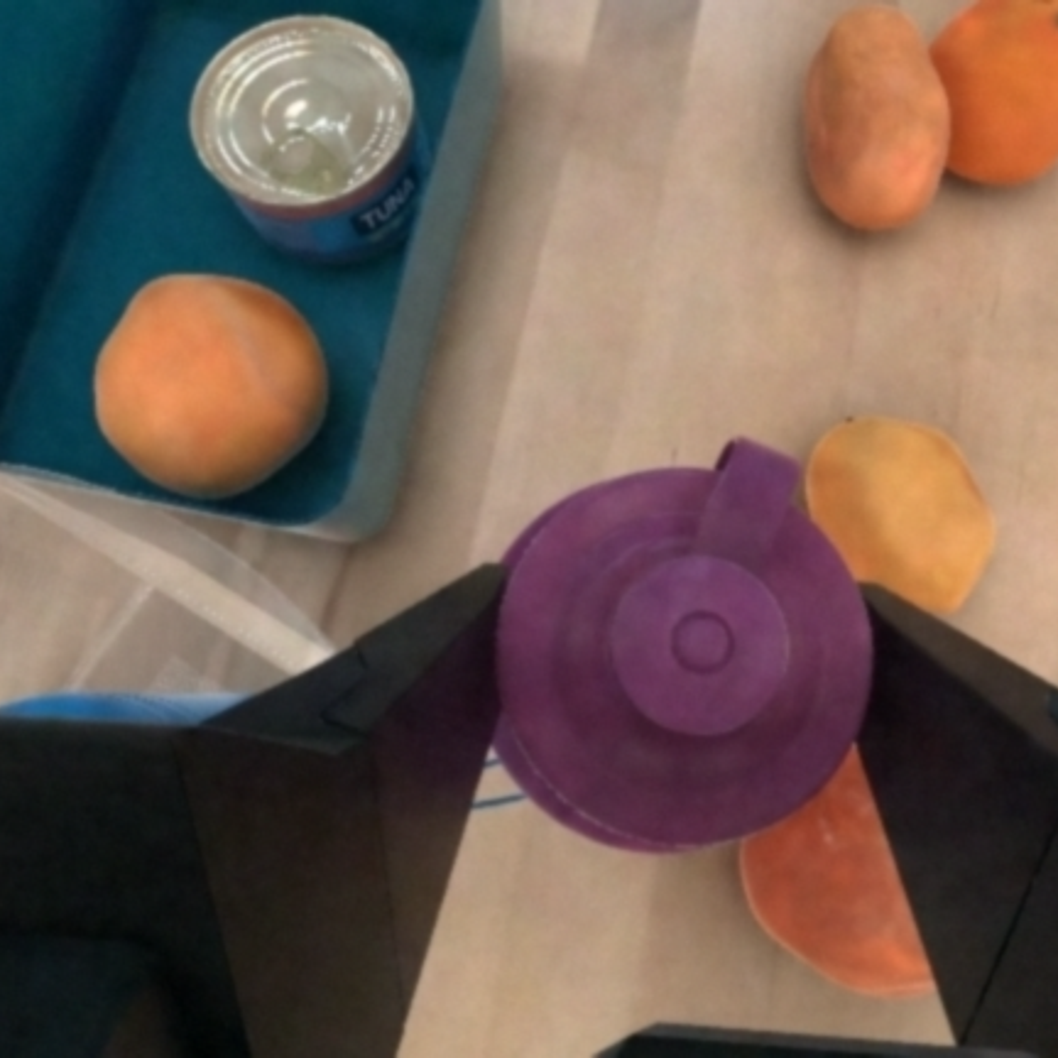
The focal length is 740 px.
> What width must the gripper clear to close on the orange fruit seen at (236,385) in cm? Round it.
8
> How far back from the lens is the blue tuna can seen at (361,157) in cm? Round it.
29
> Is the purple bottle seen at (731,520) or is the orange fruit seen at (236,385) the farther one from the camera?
orange fruit
